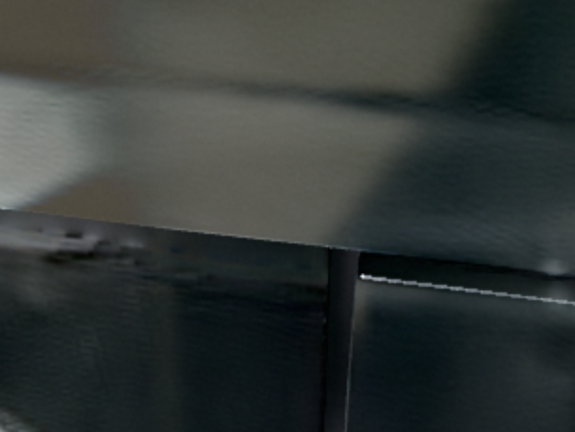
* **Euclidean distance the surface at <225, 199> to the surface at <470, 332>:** 1.9 in.
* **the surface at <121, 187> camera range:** 15.3 in.
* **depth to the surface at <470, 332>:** 15.4 in.
